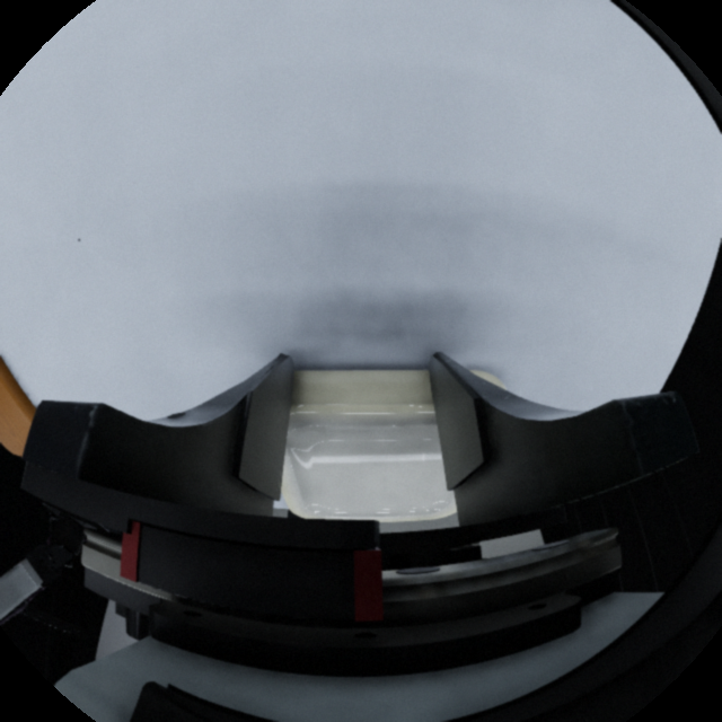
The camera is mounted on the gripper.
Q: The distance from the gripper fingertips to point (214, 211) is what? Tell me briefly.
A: Roughly 90 millimeters.
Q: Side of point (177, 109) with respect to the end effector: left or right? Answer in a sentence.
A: That's left.
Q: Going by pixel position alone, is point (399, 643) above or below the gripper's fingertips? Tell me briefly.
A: Point (399, 643) appears below the gripper's fingertips in the image.
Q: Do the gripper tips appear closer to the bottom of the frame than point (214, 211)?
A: Yes.
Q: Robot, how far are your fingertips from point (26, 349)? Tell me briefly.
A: Estimated at 275 millimeters.
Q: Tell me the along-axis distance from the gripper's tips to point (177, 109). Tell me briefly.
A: Something like 48 millimeters.
